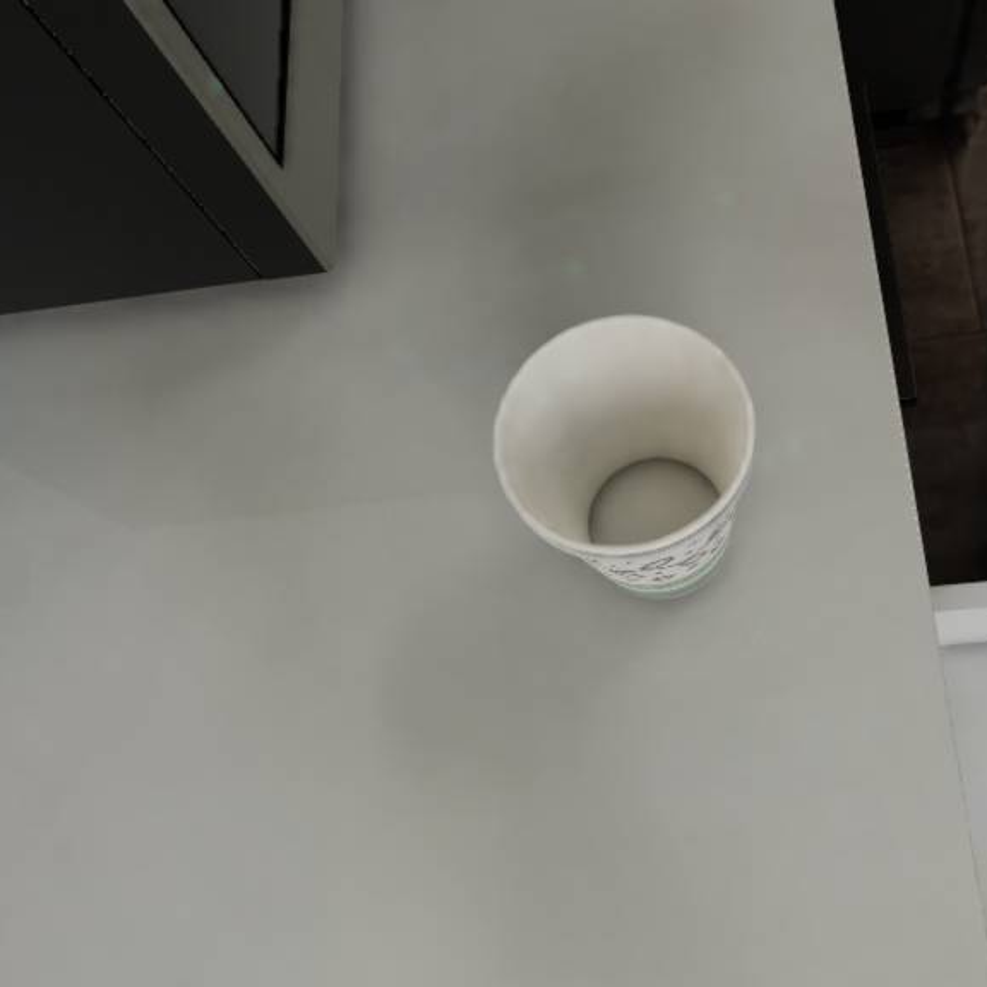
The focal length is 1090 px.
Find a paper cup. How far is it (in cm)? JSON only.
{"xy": [657, 400], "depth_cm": 43.1}
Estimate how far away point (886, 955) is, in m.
0.415
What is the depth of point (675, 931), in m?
0.431
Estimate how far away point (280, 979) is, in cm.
45.1
